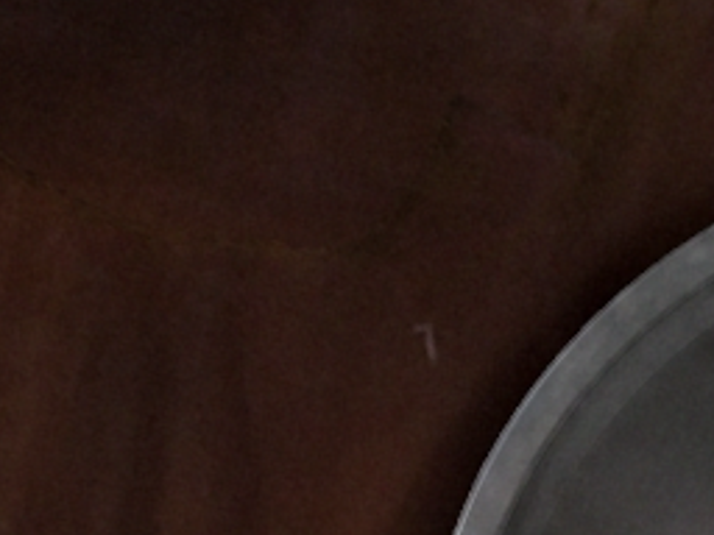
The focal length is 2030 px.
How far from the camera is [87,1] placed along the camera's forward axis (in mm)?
320

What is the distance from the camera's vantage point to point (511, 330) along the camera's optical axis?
330mm

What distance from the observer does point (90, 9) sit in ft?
1.050

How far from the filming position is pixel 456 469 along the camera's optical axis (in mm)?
336

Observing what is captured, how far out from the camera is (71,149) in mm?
325

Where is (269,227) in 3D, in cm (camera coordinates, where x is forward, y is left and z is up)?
(32.7, 1.4, 0.6)

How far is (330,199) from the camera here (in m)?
0.326

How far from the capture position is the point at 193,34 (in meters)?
0.320

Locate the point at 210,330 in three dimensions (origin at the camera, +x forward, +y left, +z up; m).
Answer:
(0.331, 0.024, -0.010)

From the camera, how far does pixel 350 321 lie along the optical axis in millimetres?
331

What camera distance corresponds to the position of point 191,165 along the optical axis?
325 mm

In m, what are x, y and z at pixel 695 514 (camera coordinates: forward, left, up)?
(0.328, -0.055, -0.040)
